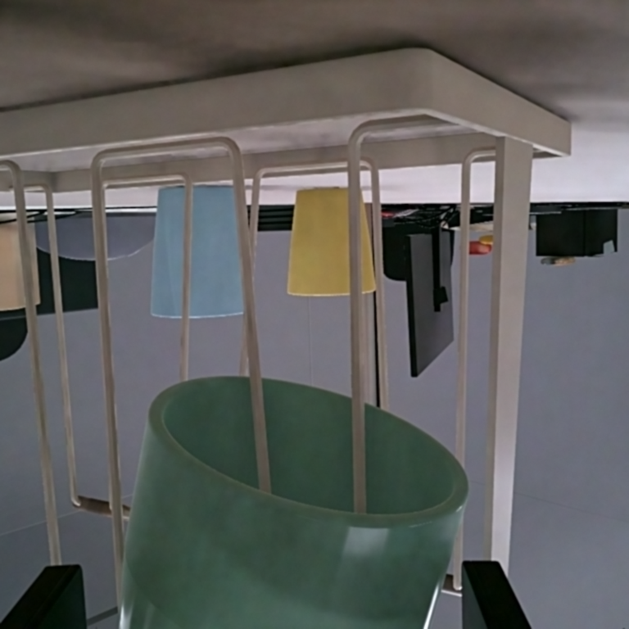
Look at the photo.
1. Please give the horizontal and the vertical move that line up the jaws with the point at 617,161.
169 mm right, 105 mm up.
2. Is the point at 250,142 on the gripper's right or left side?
Left.
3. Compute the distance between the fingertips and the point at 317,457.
34 mm.
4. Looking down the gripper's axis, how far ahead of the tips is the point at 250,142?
106 mm.
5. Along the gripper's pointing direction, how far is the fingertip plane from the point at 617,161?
269 mm.
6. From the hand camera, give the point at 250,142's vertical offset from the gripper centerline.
101 mm up.
